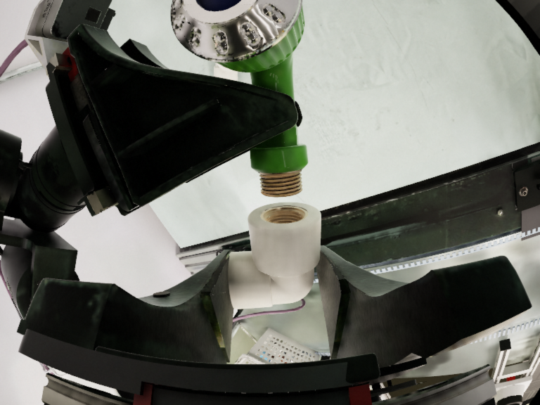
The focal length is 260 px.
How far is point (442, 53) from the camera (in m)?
0.230
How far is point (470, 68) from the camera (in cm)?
22.0
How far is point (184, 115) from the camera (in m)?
0.098
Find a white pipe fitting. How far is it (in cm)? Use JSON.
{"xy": [278, 226], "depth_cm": 11.3}
